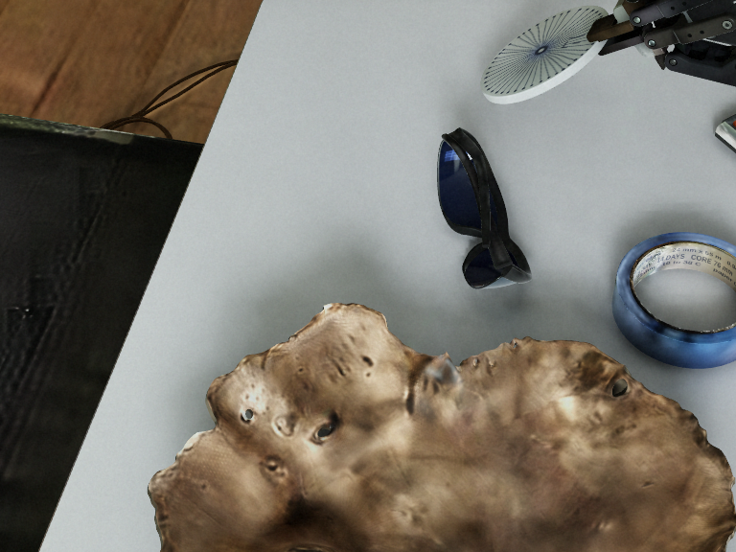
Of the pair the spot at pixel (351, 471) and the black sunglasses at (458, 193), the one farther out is the black sunglasses at (458, 193).
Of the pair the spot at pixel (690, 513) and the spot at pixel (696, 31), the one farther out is the spot at pixel (696, 31).
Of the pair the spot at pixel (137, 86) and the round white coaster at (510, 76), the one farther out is the spot at pixel (137, 86).
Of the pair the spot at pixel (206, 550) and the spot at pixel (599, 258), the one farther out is the spot at pixel (599, 258).
